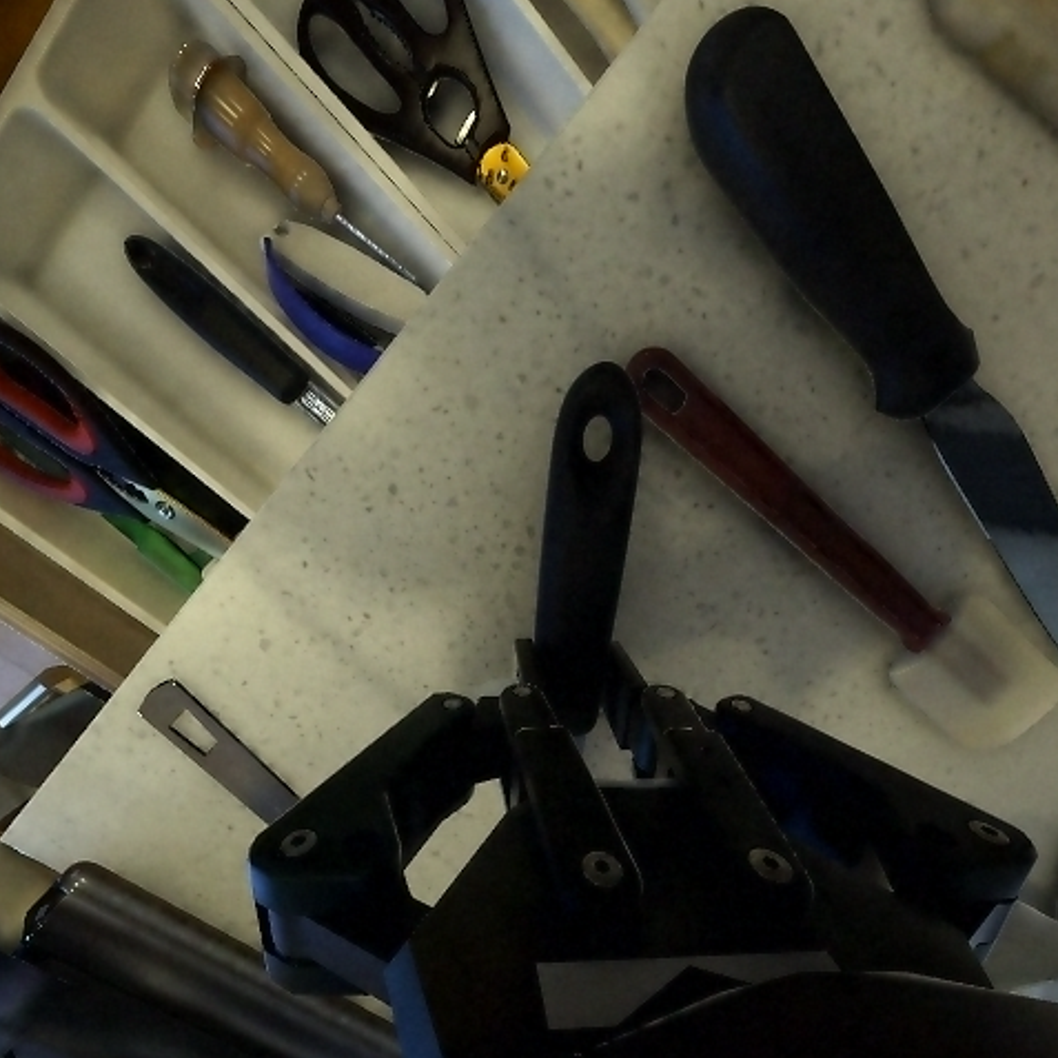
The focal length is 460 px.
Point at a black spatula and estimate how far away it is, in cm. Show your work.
Position in the image: (580, 631)
Edge pixels: (541, 550), (625, 562)
Size in pixels = sqrt((625 - 541)^2 + (562 - 550)^2) = 85 px
Real size ≈ 2.6 cm
Depth = focal length * real size / size in pixels = 460 * 2.6 / 85 = 14.1 cm
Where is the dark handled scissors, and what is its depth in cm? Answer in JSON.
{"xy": [462, 160], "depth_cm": 25.7}
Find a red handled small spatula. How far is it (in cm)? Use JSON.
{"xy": [970, 670], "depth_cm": 19.2}
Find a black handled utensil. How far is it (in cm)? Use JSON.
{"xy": [919, 362], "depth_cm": 15.1}
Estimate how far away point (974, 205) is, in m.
0.15
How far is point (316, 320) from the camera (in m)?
0.25
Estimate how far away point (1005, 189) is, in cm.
15.4
